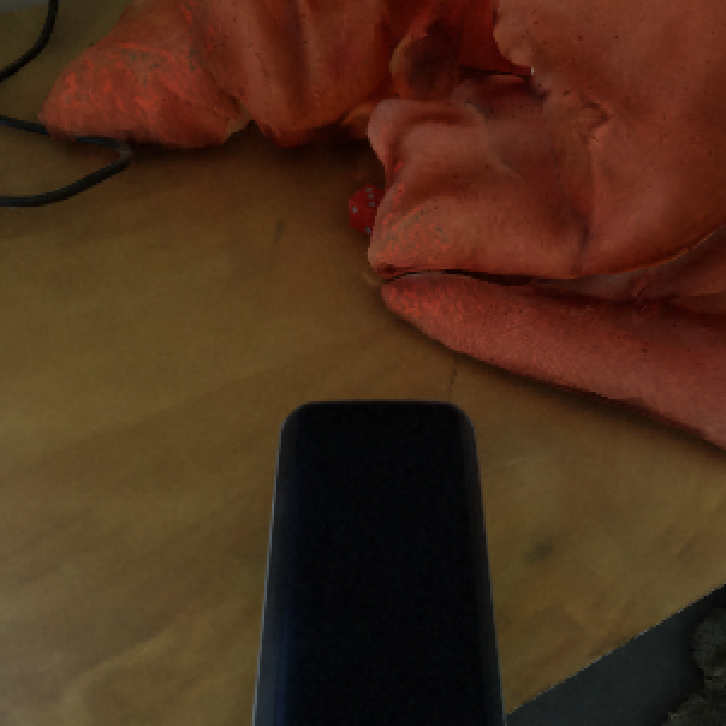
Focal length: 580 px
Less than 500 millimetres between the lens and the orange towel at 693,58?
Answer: yes
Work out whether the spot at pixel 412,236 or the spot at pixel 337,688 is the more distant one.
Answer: the spot at pixel 412,236
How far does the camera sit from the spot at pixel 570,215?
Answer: around 230 millimetres
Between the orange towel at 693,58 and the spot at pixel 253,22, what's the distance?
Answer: around 179 millimetres
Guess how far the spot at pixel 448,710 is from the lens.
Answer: around 89 millimetres
